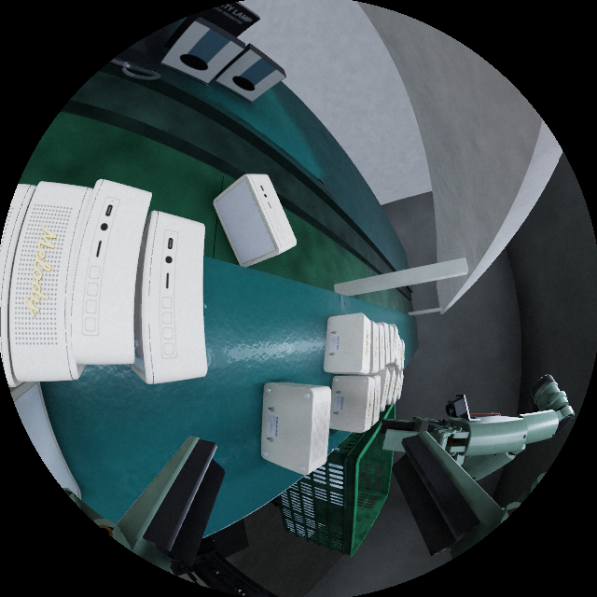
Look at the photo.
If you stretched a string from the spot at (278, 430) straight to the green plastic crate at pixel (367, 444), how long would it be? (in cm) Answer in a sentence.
The distance from the spot at (278, 430) to the green plastic crate at pixel (367, 444) is 37 centimetres.
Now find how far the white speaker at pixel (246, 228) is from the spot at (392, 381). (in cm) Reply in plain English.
Straight-line distance, the spot at (392, 381) to the white speaker at pixel (246, 228): 66 centimetres.
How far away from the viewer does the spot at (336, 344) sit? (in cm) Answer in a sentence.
The spot at (336, 344) sits 48 centimetres from the camera.
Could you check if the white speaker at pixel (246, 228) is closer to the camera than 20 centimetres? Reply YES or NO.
NO
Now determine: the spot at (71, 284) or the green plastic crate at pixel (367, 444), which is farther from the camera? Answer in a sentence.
Between the spot at (71, 284) and the green plastic crate at pixel (367, 444), the more distant from the lens is the green plastic crate at pixel (367, 444).
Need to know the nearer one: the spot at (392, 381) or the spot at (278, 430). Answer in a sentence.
In this photo, of the spot at (392, 381) and the spot at (278, 430), the one closer to the camera is the spot at (278, 430).
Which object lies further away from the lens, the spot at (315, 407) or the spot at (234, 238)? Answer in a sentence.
Out of the spot at (315, 407) and the spot at (234, 238), the one further from the camera is the spot at (234, 238).
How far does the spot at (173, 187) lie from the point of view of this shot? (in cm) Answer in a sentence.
The spot at (173, 187) has a depth from the camera of 27 centimetres.
